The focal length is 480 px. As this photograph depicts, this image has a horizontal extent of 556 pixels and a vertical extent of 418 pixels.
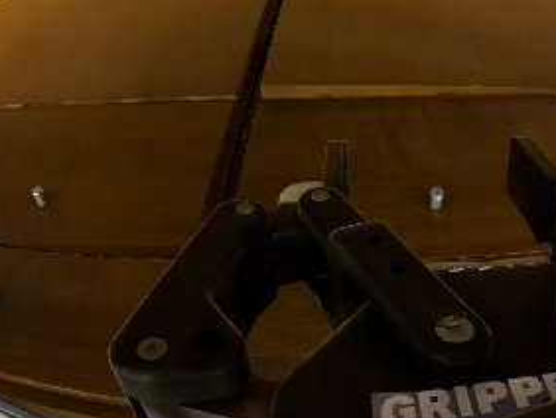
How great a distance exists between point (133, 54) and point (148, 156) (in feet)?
0.78

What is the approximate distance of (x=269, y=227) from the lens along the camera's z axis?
11.7cm

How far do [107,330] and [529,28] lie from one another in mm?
636

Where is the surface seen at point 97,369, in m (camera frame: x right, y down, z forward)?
(-0.131, 0.118, 0.323)

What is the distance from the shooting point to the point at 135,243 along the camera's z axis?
40.8 centimetres

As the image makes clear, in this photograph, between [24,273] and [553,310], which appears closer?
[553,310]

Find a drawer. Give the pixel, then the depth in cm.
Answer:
(99, 208), 44.1 cm

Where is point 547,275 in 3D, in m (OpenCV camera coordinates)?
(0.054, 0.015, 0.087)

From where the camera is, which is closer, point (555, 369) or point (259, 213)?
point (555, 369)

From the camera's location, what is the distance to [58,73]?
629mm

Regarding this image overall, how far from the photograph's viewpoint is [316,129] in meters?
0.48

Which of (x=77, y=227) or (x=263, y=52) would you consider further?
(x=263, y=52)

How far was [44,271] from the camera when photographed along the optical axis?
0.39 m

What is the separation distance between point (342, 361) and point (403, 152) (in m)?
0.39

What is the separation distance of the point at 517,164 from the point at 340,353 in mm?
104

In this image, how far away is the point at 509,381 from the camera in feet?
0.21

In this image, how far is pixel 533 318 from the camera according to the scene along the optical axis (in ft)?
0.25

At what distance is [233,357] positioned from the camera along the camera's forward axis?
3.01 inches
